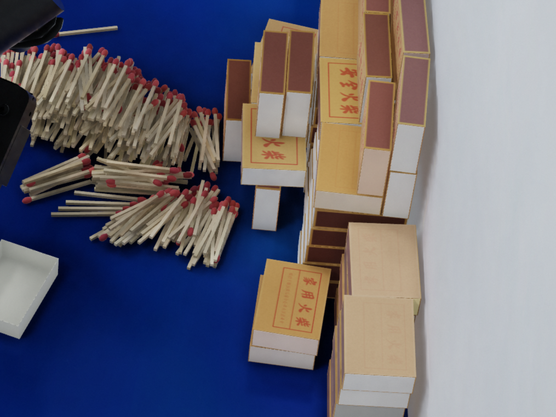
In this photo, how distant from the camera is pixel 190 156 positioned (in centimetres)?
113.8

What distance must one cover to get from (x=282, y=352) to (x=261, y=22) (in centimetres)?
26.8

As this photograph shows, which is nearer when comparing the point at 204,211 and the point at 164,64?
the point at 204,211

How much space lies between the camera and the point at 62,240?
3.575ft

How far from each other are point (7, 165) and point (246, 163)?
156mm

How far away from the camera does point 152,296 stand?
1.068 m

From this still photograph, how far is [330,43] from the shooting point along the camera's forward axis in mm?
1085

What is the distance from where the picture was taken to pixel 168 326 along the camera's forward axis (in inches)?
41.55

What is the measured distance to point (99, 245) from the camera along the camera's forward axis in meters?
1.089

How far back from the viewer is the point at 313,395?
40.64 inches

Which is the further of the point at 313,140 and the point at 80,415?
the point at 313,140

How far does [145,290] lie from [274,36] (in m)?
0.160

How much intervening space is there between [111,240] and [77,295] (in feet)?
0.127

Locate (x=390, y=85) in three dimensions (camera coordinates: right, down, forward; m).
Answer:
(0.059, -0.065, 1.017)

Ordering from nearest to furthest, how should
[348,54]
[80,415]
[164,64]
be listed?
[80,415] → [348,54] → [164,64]

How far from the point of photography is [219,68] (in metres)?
1.188

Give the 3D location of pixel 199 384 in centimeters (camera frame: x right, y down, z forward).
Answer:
(-4.2, 9.4, 103.1)
